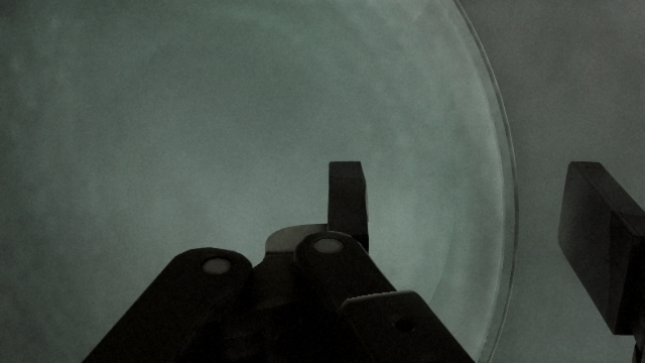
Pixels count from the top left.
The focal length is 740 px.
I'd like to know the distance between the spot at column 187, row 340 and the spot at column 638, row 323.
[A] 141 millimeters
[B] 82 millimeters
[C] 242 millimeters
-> B
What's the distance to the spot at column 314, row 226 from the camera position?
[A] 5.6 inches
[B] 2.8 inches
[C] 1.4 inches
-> A
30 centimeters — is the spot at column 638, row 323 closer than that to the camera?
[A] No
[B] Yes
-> B
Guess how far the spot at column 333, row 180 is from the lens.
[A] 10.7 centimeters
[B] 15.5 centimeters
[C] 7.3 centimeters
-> B
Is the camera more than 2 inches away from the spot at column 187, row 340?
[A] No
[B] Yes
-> B
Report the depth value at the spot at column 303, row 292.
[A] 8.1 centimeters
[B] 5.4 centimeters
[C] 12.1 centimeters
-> C
